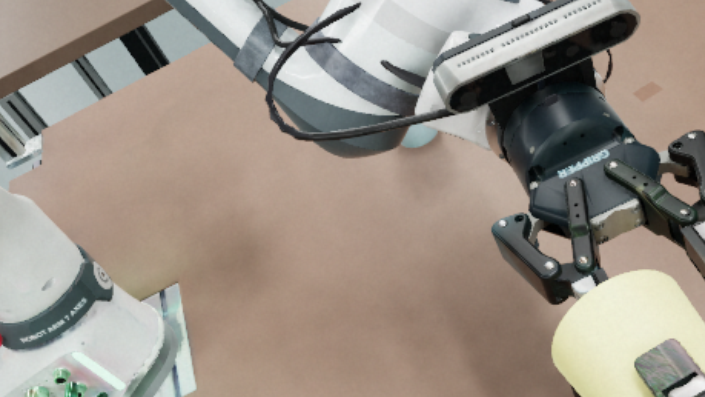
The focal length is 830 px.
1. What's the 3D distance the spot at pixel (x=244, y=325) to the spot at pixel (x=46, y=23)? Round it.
1.22 m
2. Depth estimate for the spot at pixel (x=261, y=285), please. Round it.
1.04 m
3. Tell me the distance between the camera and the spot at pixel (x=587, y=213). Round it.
0.46 m
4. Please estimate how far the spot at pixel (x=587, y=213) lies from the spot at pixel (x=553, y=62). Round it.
0.09 m
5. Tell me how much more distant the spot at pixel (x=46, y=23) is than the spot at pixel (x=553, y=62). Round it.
1.47 m
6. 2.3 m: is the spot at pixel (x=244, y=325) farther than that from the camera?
no
